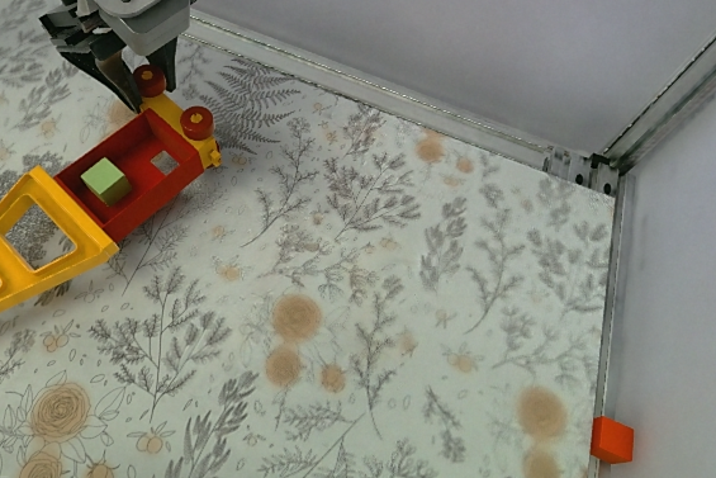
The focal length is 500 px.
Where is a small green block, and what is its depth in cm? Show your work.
Pixel: (112, 189)
Endpoints: (93, 166), (121, 198)
Apparent size = sqrt((121 - 93)^2 + (198 - 166)^2) = 43 px
Actual size ≈ 3.4 cm
Depth = focal length * actual size / apparent size = 500 * 3.4 / 43 = 39.5 cm
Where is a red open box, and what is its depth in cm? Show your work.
Pixel: (150, 185)
Endpoints: (83, 211), (178, 133)
Apparent size = sqrt((178 - 83)^2 + (211 - 133)^2) = 123 px
Actual size ≈ 9.7 cm
Depth = focal length * actual size / apparent size = 500 * 9.7 / 123 = 39.4 cm
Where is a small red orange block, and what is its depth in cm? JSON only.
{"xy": [619, 440], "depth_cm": 37.2}
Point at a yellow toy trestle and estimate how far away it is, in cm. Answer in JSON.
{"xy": [6, 256], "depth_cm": 37.1}
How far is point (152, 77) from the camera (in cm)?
42.4
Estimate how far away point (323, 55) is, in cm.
64.0
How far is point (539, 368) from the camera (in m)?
0.40
